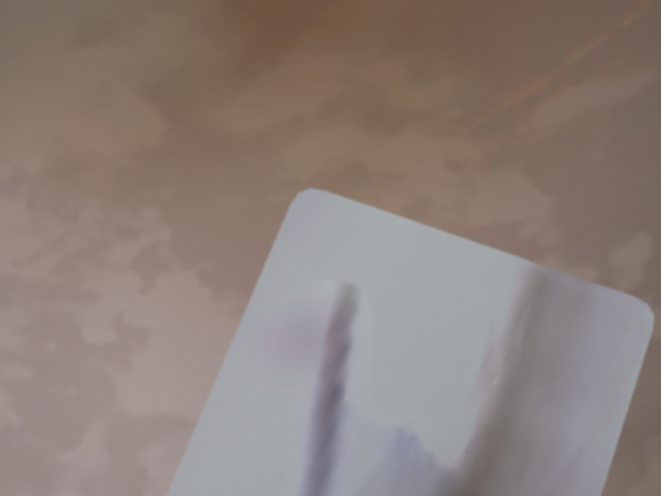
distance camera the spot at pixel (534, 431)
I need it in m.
The spot at pixel (534, 431) sits about 1.41m away.
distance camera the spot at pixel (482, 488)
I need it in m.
The spot at pixel (482, 488) sits about 1.39m away.
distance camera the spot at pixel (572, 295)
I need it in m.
The spot at pixel (572, 295) sits about 1.46m away.
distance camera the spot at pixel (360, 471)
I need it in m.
The spot at pixel (360, 471) sits about 1.39m away.
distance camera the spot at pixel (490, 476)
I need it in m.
The spot at pixel (490, 476) sits about 1.39m away.
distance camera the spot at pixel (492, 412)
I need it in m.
The spot at pixel (492, 412) sits about 1.42m away.
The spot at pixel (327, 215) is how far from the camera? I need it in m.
1.49m.
